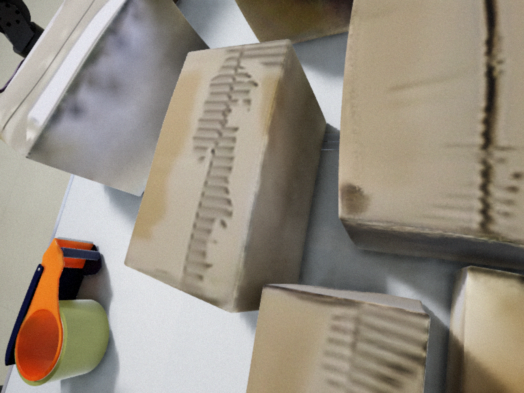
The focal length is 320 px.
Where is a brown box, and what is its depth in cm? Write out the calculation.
Position in the image: (205, 180)
Endpoints: (203, 300), (276, 40)
Apparent size = sqrt((276 - 203)^2 + (300 - 40)^2) = 270 px
Physical size: about 19.3 cm
Distance from the camera = focal length * physical size / apparent size = 320 * 19.3 / 270 = 22.9 cm
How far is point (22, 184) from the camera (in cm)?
186.9
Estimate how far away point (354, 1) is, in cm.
24.6
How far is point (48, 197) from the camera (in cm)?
173.2
